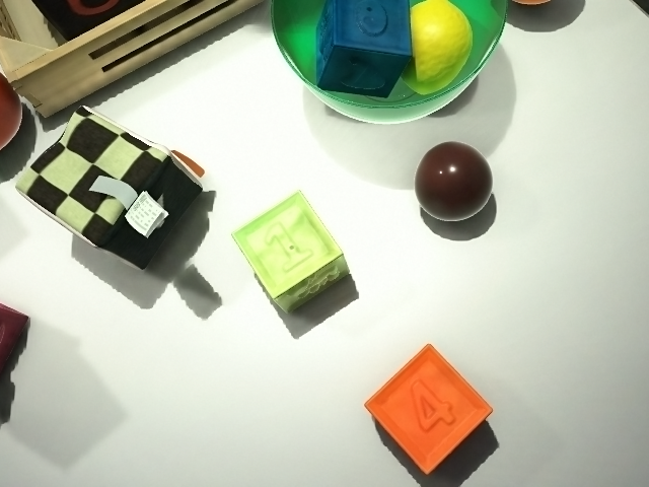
Which is nearer to us in this shot, point (236, 394) or the orange cube located at (404, 405)?
orange cube located at (404, 405)

is point (646, 355) further away than 0.18 m from cam
Write 1 for yes and 0 for no.
1

Estimate the true distance between the orange cube located at (404, 405) and the small light green block located at (281, 246). Give it in m. Roughly is fine. Number only.
0.13

How far away from the viewer does the small light green block located at (281, 246) sit in m? Roughly is fine. Number only.
0.44

please estimate depth for point (199, 180)
Give it in m. Roughly is fine. Number only.
0.51

Taking depth into account, what's the distance between point (199, 180) and point (358, 167) in m? Roughly is fine. Number only.
0.12

Compute the norm of the vector from point (577, 80) to point (146, 340). Give it in m. Roughly is fine. Number only.
0.37

